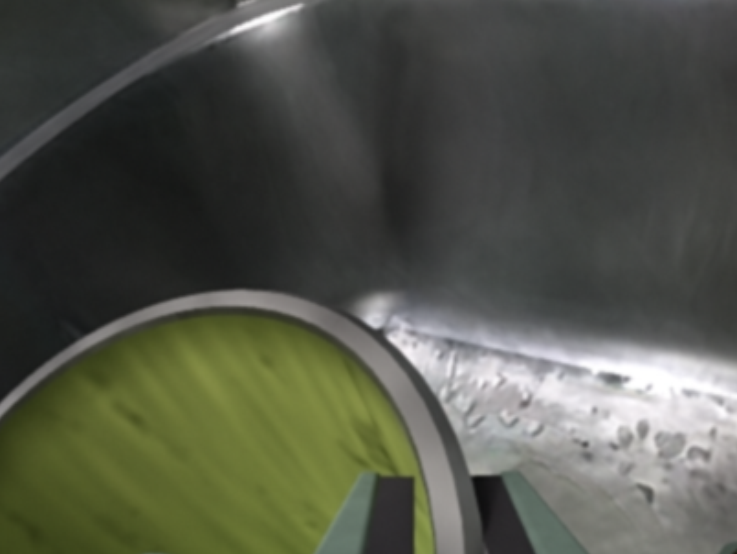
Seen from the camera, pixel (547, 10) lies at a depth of 21 centimetres.
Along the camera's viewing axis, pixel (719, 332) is 26 centimetres out.
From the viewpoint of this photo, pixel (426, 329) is 39 centimetres away.
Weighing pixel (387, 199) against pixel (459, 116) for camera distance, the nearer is pixel (459, 116).
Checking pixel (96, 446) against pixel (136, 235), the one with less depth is pixel (96, 446).
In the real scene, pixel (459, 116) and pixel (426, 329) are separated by 18 centimetres, point to point.
